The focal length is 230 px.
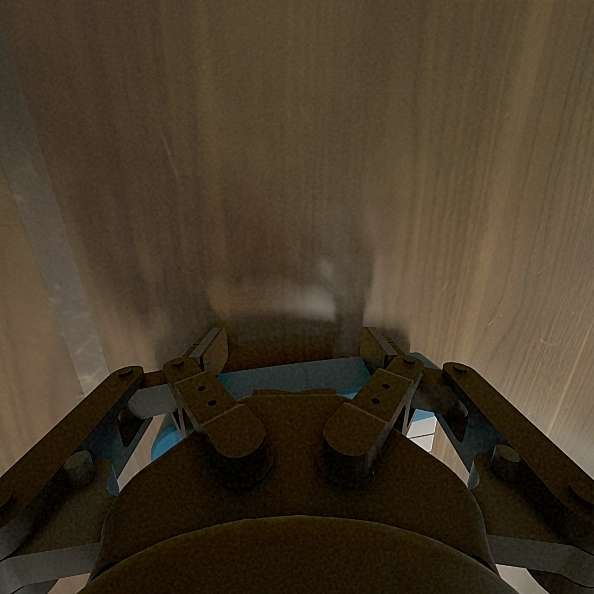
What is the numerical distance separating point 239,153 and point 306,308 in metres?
0.094

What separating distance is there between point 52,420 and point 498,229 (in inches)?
12.42

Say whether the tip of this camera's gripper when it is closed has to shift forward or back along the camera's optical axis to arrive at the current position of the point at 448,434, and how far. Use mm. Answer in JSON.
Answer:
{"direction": "back", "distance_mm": 61}

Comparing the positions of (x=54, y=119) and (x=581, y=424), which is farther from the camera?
(x=581, y=424)

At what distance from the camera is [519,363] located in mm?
187

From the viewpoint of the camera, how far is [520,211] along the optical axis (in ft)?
0.490

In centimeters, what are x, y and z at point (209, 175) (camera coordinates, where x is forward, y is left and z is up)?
(12.1, 4.6, 6.4)

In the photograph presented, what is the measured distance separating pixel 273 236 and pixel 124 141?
0.276 ft

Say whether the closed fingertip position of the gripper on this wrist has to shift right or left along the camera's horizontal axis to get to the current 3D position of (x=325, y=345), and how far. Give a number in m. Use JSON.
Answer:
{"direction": "right", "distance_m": 0.021}

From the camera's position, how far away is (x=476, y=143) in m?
0.133

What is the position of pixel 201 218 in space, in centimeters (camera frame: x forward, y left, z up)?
(12.6, 5.2, 4.3)

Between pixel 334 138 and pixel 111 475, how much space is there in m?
0.163

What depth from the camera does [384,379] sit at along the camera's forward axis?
0.081 metres

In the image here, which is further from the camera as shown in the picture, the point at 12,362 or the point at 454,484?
the point at 12,362

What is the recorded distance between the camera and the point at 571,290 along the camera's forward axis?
17.2 cm

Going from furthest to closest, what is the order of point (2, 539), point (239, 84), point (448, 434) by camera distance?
point (239, 84) > point (448, 434) > point (2, 539)

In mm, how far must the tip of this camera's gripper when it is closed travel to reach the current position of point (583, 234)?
213

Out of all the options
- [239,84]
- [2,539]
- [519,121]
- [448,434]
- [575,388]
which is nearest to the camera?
[2,539]

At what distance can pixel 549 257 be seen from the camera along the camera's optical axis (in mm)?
162

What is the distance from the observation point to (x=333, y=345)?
0.523ft

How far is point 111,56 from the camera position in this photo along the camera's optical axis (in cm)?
10.3

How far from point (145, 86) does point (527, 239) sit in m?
0.240

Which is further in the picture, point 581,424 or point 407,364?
point 581,424

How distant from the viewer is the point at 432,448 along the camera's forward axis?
0.202 m

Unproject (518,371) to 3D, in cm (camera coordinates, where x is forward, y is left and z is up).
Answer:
(18.9, -18.2, -6.1)

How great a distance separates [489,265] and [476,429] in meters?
0.128

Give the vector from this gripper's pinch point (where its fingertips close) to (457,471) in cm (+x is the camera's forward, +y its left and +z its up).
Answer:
(6.3, -15.2, -13.7)
